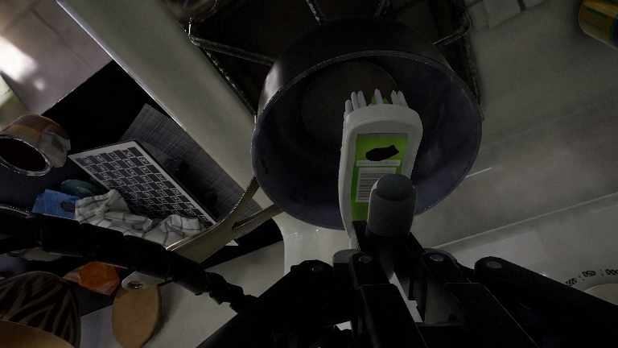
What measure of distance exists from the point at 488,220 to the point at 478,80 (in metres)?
0.14

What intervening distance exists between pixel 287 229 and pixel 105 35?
29.8cm

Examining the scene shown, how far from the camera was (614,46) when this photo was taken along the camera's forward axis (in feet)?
0.82

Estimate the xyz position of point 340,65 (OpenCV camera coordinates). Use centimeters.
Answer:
(2.6, -8.7, 25.5)

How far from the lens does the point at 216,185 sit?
641 millimetres

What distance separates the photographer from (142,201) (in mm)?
640

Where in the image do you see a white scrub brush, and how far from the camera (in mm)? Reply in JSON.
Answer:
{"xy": [376, 143], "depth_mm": 147}

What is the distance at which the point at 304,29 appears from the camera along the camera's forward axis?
12.04 inches

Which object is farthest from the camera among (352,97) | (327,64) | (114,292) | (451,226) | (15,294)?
(114,292)

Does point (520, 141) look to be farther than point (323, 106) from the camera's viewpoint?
Yes

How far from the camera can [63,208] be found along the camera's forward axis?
0.65 m

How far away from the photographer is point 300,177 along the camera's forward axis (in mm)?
315

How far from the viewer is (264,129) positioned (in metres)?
0.28

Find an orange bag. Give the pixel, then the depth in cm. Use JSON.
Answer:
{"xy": [101, 273], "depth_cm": 80.9}

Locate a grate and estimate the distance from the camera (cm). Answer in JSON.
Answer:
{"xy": [194, 31], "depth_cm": 26.4}

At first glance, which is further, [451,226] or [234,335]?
[451,226]

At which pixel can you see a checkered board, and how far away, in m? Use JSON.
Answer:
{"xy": [171, 184], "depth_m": 0.555}

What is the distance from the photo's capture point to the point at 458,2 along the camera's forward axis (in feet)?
0.88

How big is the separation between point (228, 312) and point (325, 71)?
642mm

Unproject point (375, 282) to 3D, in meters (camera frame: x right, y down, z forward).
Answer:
(0.022, 0.036, 0.105)

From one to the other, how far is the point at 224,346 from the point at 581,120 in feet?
1.38
